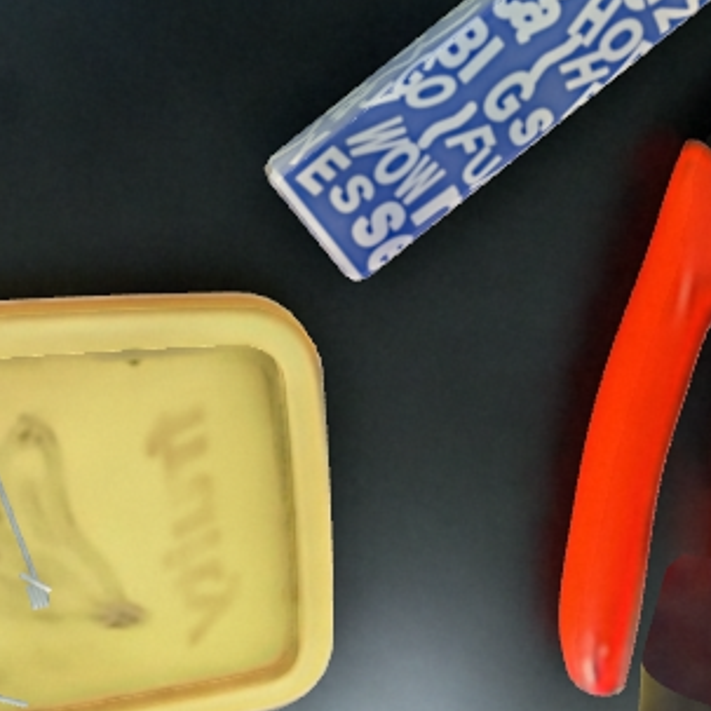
So how far is the surface at [585, 390] from the blue patterned vape pen at pixel [374, 141]? -> The distance is about 7 cm.
Now find how far the surface at [109, 547] is from the red handled shears at pixel [695, 273]. -> roughly 11 cm
What distance separates the surface at [346, 249] from the camera? -> The camera is 18 cm from the surface at [346, 249].
Estimate the true distance between the surface at [29, 531] and the surface at [268, 217]. -> It's about 6 cm.
Kindly provide the distance between the surface at [569, 489] and the surface at [346, 249]. -> Around 7 cm.
From where this photo was taken, how far away is the red handled shears at pixel [695, 273]? -> Its depth is about 20 cm.
Find the depth of the blue patterned vape pen at pixel [374, 141]. -> I'd estimate 18 cm.
